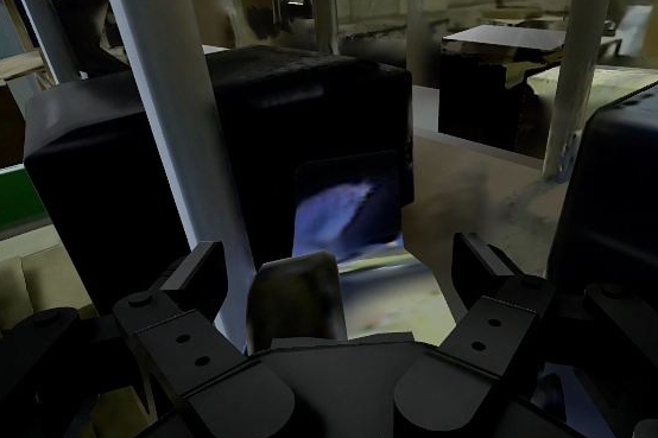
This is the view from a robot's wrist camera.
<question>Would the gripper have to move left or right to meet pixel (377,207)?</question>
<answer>right</answer>
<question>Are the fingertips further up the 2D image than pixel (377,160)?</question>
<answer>no</answer>
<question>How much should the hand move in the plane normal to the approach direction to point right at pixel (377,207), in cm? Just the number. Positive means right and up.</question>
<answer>[2.6, -2.0]</answer>
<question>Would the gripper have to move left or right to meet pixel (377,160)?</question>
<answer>right</answer>
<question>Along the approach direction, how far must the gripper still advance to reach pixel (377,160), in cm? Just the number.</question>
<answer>14.9</answer>
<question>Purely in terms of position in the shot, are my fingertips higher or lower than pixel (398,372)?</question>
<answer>higher</answer>
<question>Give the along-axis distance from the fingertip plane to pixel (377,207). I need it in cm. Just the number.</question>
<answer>12.1</answer>
